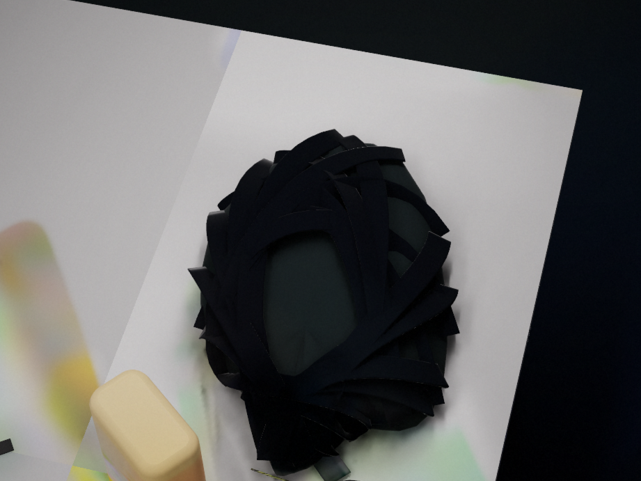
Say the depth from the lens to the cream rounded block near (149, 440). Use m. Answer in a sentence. The camera is 2.03 m from the cream rounded block near (149, 440).
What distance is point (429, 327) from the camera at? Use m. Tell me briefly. 2.41 m from the camera.
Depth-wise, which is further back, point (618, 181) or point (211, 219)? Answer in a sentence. Point (618, 181) is farther.
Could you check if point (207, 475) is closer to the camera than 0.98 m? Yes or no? no
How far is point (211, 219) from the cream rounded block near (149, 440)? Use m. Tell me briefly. Looks like 0.56 m.
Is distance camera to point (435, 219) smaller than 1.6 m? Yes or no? no
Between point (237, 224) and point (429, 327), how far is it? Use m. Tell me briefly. 0.32 m or so.
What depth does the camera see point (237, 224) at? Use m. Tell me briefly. 2.46 m or so.
